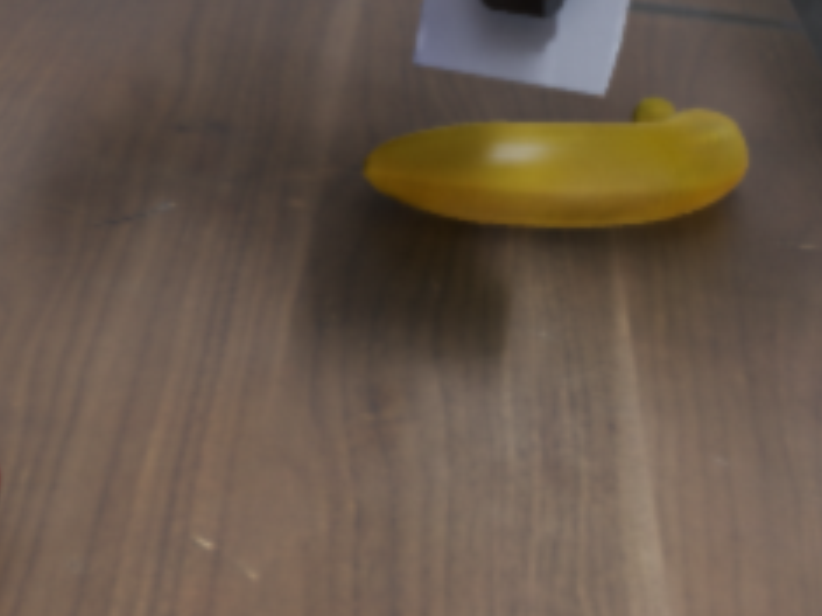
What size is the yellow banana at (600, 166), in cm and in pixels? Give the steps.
Real span ≈ 13.8 cm
Opposite edges: (384, 195), (747, 147)
Apparent span = √((747 − 384)² + (195 − 147)²) = 366 px
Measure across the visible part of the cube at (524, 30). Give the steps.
Real span ≈ 5.2 cm
Opposite edges: (420, 13), (618, 46)
Apparent span = √((618 − 420)² + (46 − 13)²) = 201 px
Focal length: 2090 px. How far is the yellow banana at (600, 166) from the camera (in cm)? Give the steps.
Distance from the camera = focal length × real span / apparent span = 2090 × 13.8 / 366 = 78.8 cm
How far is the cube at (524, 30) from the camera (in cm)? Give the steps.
Distance from the camera = focal length × real span / apparent span = 2090 × 5.2 / 201 = 54.1 cm
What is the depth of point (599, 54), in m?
0.54
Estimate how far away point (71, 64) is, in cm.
85.1
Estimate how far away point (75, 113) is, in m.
0.80
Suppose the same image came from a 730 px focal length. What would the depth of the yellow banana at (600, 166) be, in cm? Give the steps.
Distance from the camera = focal length × real span / apparent span = 730 × 13.8 / 366 = 27.5 cm
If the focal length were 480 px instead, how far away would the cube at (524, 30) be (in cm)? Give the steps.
Distance from the camera = focal length × real span / apparent span = 480 × 5.2 / 201 = 12.4 cm
